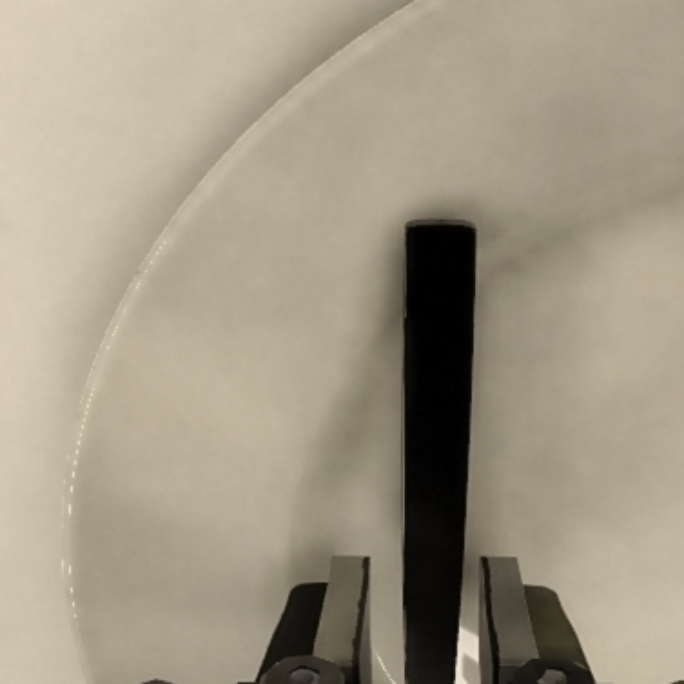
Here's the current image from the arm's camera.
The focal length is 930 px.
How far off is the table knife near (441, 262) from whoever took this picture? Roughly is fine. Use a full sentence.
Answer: The image puts the table knife near (441, 262) at a depth of 0.14 metres.
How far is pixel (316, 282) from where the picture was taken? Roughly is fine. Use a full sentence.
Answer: The camera sees pixel (316, 282) at a depth of 0.15 metres.
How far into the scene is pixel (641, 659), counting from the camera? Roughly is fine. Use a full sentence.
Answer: The camera sees pixel (641, 659) at a depth of 0.19 metres.
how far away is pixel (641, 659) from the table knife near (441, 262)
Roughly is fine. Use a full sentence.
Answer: In the real scene, the table knife near (441, 262) and pixel (641, 659) are separated by 0.11 metres, point to point.
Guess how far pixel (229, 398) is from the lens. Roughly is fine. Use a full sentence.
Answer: Relative to the camera, pixel (229, 398) sits at a depth of 0.16 metres.
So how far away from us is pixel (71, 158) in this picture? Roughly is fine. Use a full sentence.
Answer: The distance from the camera to pixel (71, 158) is 0.17 metres.
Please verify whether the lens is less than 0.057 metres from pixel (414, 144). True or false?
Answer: false
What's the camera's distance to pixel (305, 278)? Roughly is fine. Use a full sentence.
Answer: From the viewpoint of this photo, pixel (305, 278) is 0.15 metres away.
